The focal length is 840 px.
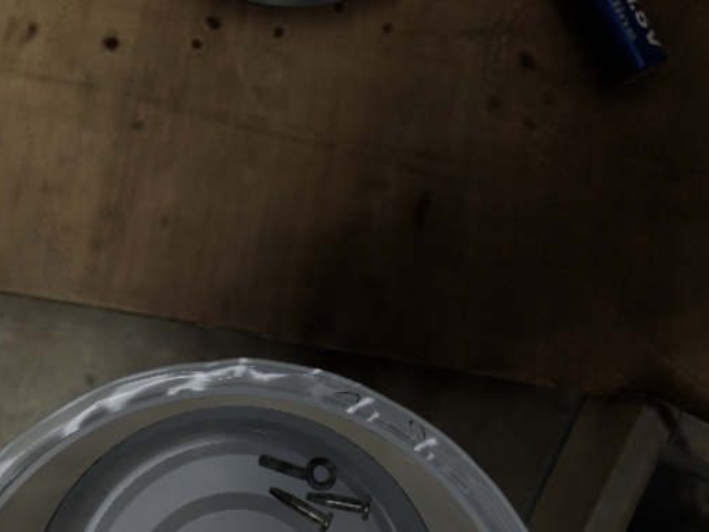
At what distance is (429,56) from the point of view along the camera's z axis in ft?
0.672

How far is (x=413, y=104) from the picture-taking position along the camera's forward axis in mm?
202

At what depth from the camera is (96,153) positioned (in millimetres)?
192

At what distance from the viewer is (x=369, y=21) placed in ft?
0.669

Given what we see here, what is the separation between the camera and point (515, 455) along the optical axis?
21.6 cm

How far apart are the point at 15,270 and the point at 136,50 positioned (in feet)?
0.196

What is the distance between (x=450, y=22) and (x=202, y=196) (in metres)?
0.073

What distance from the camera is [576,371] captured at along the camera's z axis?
0.199m

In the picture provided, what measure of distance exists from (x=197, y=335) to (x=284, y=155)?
2.01 inches

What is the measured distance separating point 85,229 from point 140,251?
1.4 cm

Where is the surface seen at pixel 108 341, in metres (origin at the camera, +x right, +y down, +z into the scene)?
(-0.062, 0.019, 0.207)

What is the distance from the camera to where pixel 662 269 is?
0.205 meters

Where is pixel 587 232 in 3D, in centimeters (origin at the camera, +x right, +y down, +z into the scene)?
(5.3, -0.8, 20.4)

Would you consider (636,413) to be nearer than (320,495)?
Yes

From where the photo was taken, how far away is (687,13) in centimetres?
21.6

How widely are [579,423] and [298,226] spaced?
0.269 ft

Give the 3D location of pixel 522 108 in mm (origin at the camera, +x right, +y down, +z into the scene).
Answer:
(39, -38, 206)

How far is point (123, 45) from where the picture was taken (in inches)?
7.71

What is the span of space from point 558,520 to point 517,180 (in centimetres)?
7.6
